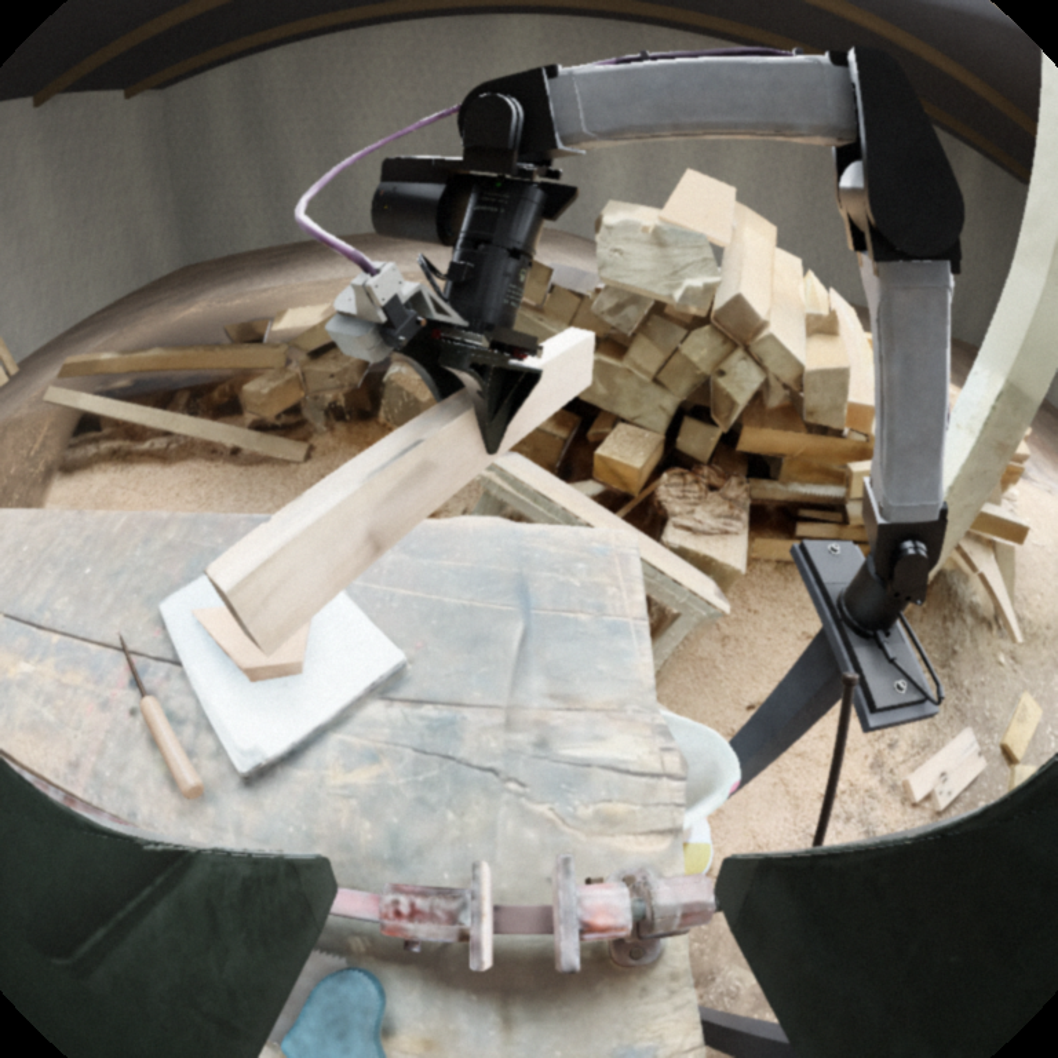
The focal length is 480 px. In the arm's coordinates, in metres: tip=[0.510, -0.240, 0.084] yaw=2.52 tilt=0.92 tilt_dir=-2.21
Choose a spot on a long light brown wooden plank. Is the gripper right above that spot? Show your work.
Long light brown wooden plank: at (277, 583)
Going straight down, the gripper lands at: (517, 908)
Offset right in the image ≈ -0.139 m
Offset up in the image ≈ 0.148 m
Image right, in the arm's axes = (cos(yaw), sin(yaw)) = (cos(2.52), sin(2.52)) = (-0.813, 0.582)
Image up, in the arm's axes = (-sin(yaw), cos(yaw)) = (-0.582, -0.813)
Move = offset right · image right + offset up · image up = -0.139 · (-0.813, 0.582) + 0.148 · (-0.582, -0.813) = (0.027, -0.201) m
Target = tip + move = (0.510, -0.240) + (0.027, -0.201) = (0.537, -0.441) m
Length of the move = √(0.027² + (-0.201)²) = 0.203 m
Lined up (within 0.02 m)? 0.203 ≥ 0.02, so no
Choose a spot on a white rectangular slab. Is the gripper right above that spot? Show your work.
White rectangular slab: at (250, 711)
Going straight down, the gripper lands at: (517, 908)
Offset right in the image ≈ -0.217 m
Offset up in the image ≈ 0.128 m
Image right, in the arm's axes = (cos(yaw), sin(yaw)) = (cos(2.52), sin(2.52)) = (-0.813, 0.582)
Image up, in the arm's axes = (-sin(yaw), cos(yaw)) = (-0.582, -0.813)
Move = offset right · image right + offset up · image up = -0.217 · (-0.813, 0.582) + 0.128 · (-0.582, -0.813) = (0.102, -0.230) m
Target = tip + move = (0.510, -0.240) + (0.102, -0.230) = (0.612, -0.470) m
Length of the move = √(0.102² + (-0.230)²) = 0.252 m
Lined up (within 0.02 m)? 0.252 ≥ 0.02, so no
